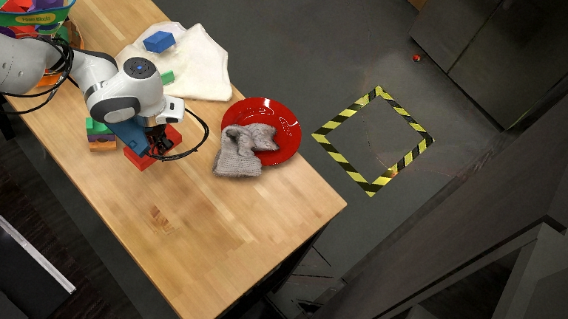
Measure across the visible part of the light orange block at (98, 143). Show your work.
True size ≈ 7.6 cm
Opposite edges: (89, 145), (116, 142)
Apparent size = √((116 − 89)² + (145 − 142)²) = 27 px
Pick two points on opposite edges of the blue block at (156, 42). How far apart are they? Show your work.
True size ≈ 10.3 cm
Opposite edges: (146, 49), (172, 34)
Apparent size = √((172 − 146)² + (49 − 34)²) = 30 px
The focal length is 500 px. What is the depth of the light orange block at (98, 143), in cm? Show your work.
Distance = focal length × true size ÷ apparent size = 500 × 7.6 ÷ 27 = 140.7 cm
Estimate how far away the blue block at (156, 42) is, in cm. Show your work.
Distance = focal length × true size ÷ apparent size = 500 × 10.3 ÷ 30 = 171.7 cm
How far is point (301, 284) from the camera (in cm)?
244.5
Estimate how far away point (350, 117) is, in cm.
299.8
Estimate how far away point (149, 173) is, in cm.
148.2
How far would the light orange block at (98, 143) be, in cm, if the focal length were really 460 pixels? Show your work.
Distance = focal length × true size ÷ apparent size = 460 × 7.6 ÷ 27 = 129.5 cm
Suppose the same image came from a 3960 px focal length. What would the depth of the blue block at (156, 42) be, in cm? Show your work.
Distance = focal length × true size ÷ apparent size = 3960 × 10.3 ÷ 30 = 1359.6 cm
